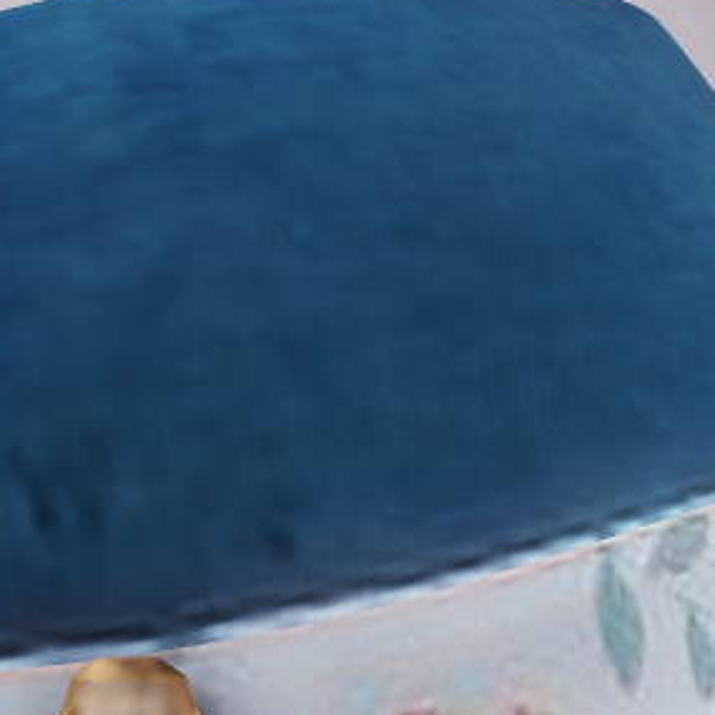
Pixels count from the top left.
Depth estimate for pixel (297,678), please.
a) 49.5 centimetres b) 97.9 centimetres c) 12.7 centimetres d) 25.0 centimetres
c
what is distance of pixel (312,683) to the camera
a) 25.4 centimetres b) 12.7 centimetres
b
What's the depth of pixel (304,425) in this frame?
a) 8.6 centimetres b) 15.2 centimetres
b
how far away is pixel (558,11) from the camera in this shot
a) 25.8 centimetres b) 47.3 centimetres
a
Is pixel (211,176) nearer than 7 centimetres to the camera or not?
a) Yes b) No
b
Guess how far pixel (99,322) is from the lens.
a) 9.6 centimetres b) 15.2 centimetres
b
